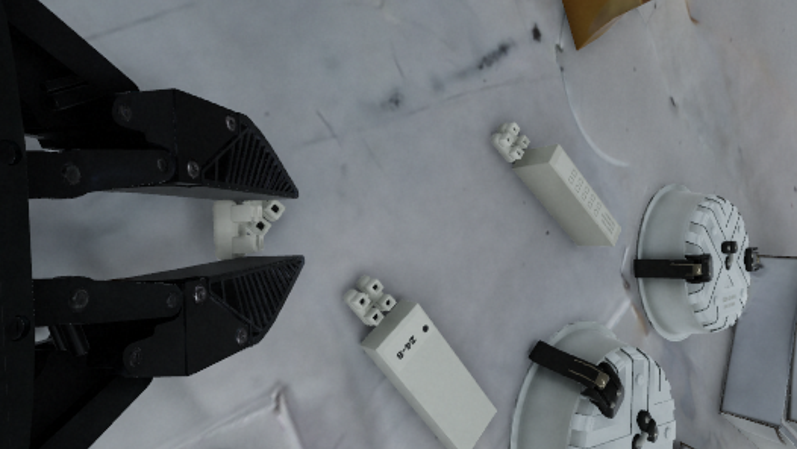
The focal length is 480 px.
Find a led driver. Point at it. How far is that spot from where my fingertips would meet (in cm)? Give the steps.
Where the fingertips would meet: pixel (269, 227), depth ≈ 19.2 cm
Led driver: pixel (394, 345), depth ≈ 25.6 cm
Forward = object depth - fingertip depth = 25.6 - 19.2 = 6.4 cm
Right of the fingertips ≈ 4.1 cm
Down from the fingertips ≈ 6.4 cm
Distance = sqrt(forward^2 + right^2 + down^2) = sqrt(6.4^2 + 4.1^2 + 6.4^2) = 9.9 cm
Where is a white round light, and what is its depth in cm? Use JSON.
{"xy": [709, 254], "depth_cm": 43.0}
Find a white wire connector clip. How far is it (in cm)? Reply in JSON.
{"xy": [228, 223], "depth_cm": 18.1}
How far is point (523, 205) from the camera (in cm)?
35.3
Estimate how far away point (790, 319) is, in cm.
55.8
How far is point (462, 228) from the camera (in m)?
0.32
